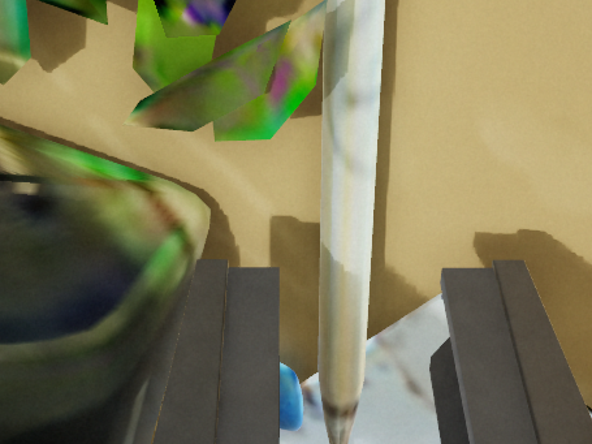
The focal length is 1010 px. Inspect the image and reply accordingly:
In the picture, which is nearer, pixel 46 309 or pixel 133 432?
pixel 46 309

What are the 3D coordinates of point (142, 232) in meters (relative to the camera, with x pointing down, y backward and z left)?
(0.002, -0.159, 0.024)

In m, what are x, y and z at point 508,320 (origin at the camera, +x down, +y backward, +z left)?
(0.014, -0.139, -0.029)

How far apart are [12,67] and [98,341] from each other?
0.043 metres

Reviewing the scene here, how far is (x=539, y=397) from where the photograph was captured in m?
0.127

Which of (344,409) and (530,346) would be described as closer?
(530,346)

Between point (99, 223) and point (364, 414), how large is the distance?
67 millimetres

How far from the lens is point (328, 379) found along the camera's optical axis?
0.178 metres

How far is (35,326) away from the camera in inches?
5.48

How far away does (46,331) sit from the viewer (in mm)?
139

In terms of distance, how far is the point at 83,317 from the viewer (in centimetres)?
14.3

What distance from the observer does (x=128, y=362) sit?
15.0 cm

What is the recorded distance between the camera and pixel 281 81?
0.438 feet

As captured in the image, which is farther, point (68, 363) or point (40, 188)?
point (40, 188)

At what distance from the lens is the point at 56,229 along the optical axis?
155 millimetres

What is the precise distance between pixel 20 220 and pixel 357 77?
2.19 inches

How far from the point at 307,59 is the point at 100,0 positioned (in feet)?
0.106
